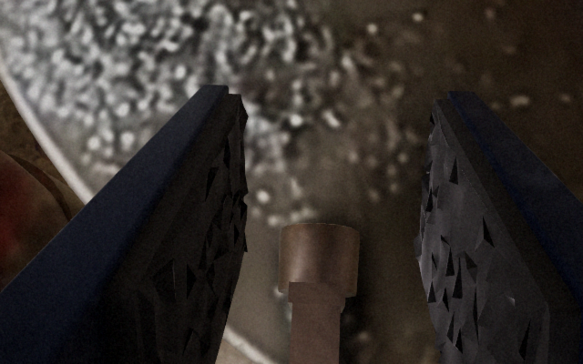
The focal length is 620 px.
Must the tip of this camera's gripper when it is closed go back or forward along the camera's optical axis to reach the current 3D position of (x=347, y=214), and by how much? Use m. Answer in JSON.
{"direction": "forward", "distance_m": 0.023}

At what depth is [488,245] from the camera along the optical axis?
0.052 metres

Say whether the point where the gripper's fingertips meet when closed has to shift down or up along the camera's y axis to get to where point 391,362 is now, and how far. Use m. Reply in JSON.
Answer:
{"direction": "down", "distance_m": 0.032}

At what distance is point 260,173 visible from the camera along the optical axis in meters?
0.117

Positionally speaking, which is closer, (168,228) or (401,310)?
(168,228)

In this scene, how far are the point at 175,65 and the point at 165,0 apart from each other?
16mm

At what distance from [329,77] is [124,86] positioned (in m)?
0.041

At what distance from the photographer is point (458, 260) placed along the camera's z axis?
64mm

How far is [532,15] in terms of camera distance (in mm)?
125

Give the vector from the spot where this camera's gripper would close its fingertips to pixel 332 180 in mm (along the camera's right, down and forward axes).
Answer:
(2, 0, 25)

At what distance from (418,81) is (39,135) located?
0.247ft

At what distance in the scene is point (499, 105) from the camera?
0.119 metres

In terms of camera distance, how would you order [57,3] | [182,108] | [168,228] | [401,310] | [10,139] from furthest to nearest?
1. [10,139]
2. [57,3]
3. [401,310]
4. [182,108]
5. [168,228]

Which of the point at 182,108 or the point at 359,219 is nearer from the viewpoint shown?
the point at 182,108

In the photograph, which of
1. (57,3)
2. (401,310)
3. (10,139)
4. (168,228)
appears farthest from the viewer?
(10,139)

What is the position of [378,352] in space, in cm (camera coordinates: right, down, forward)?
(1.5, 3.0, 10.6)

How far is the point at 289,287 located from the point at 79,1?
7.8 centimetres

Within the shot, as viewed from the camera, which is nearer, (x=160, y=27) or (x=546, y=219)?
(x=546, y=219)

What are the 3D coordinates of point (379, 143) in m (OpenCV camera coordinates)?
(0.017, -0.007, 0.118)

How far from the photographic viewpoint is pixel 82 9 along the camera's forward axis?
12.9 cm

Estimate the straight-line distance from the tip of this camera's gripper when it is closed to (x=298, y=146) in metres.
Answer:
0.029

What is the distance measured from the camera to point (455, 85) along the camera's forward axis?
121 mm

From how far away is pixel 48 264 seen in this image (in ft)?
0.137

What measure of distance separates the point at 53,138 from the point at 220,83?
0.035 meters

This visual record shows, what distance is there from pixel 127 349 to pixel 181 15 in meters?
0.098

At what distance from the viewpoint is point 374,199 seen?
0.375 feet

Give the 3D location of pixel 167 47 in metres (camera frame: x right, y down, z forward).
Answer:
(-0.025, -0.027, 0.126)
